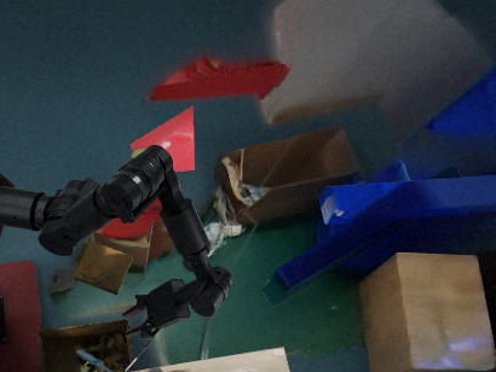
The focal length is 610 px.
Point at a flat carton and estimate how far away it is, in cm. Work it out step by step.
Location: (99, 262)
Endpoints: (81, 258), (125, 275)
Span in pixels = √((125 − 81)² + (275 − 258)²) = 47 px
Actual span ≈ 16.6 cm
Distance = focal length × actual span ÷ span in pixels = 610 × 16.6 ÷ 47 = 215.4 cm
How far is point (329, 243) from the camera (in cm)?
248.8
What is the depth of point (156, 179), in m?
1.135
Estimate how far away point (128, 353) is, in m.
2.440
